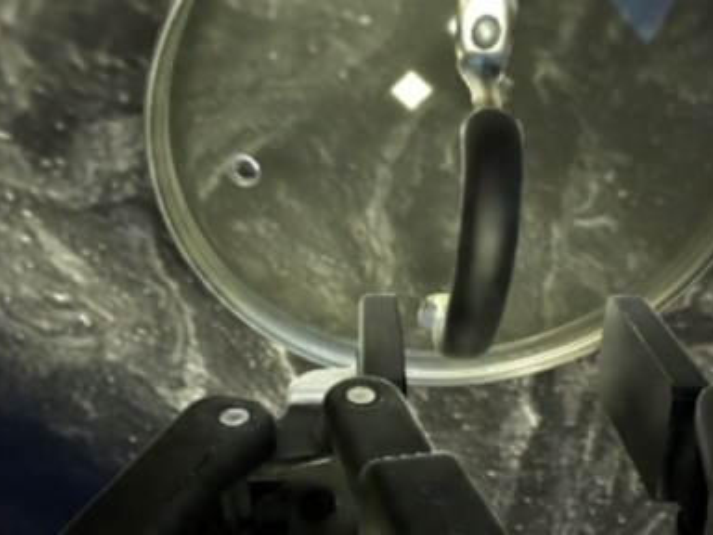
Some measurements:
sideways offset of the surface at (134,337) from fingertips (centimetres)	left: 10
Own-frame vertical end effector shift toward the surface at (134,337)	down
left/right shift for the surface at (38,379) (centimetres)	left: 14
